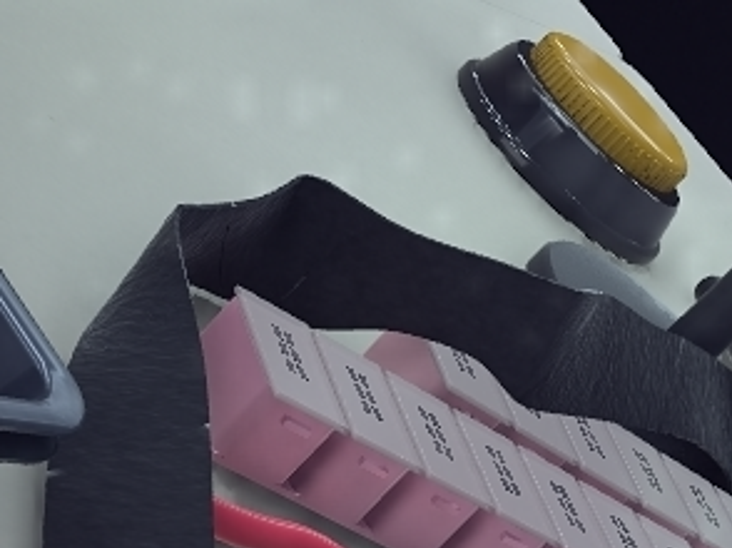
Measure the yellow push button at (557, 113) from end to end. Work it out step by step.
Actual size ≈ 7.7 cm
Opposite edges: (495, 51), (669, 225)
Size in the image = √((669 - 495)² + (225 - 51)²) = 246 px
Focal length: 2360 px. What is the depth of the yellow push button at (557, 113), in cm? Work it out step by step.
Depth = focal length · actual size / size in the image = 2360 · 7.7 / 246 = 73.9 cm
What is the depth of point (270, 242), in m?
0.47
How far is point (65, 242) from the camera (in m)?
0.43
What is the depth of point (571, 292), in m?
0.48
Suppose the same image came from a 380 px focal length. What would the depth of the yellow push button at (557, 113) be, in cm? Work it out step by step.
Depth = focal length · actual size / size in the image = 380 · 7.7 / 246 = 11.9 cm
